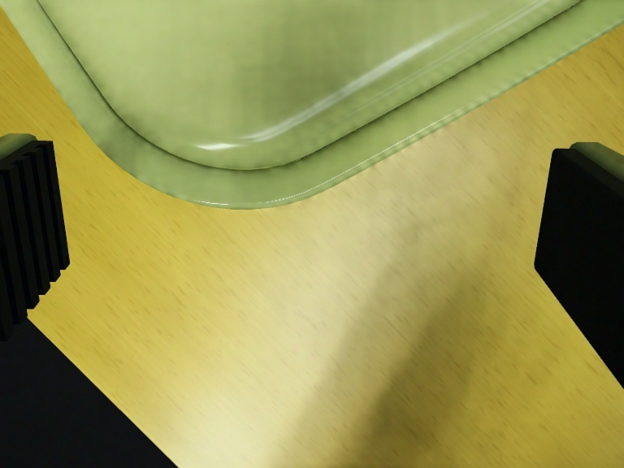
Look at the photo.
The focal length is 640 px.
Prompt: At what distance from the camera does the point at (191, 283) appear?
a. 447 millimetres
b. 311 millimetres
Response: a. 447 millimetres

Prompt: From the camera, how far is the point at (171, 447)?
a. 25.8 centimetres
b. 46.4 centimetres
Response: b. 46.4 centimetres

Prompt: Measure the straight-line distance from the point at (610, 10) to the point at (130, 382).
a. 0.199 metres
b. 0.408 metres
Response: b. 0.408 metres

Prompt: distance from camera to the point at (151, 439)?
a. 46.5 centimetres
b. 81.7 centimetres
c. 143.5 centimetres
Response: a. 46.5 centimetres

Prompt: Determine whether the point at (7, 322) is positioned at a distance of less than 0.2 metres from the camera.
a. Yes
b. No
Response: a. Yes

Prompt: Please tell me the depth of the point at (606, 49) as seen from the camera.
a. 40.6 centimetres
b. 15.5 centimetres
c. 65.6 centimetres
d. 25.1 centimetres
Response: a. 40.6 centimetres

